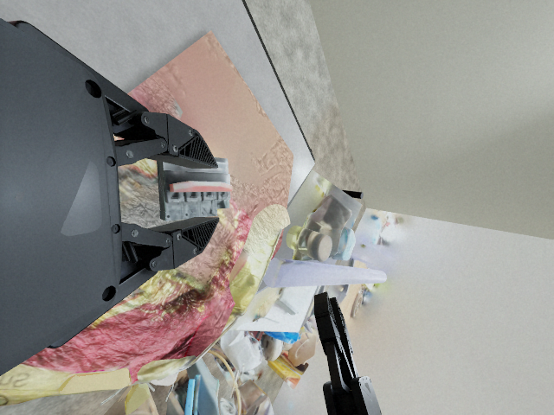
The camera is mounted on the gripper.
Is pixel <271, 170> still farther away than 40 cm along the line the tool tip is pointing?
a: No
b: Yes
a: No
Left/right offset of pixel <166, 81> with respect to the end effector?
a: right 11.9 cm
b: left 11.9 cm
b: left 11.9 cm
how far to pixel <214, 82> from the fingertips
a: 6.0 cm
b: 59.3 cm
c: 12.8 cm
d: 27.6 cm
d: 27.6 cm
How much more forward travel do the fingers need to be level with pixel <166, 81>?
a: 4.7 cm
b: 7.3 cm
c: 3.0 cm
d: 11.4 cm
d: 11.4 cm
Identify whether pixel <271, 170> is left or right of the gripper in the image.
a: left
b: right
b: right
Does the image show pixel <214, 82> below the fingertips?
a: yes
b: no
b: no
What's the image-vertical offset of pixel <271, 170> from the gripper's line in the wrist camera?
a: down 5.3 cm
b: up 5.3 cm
b: up 5.3 cm
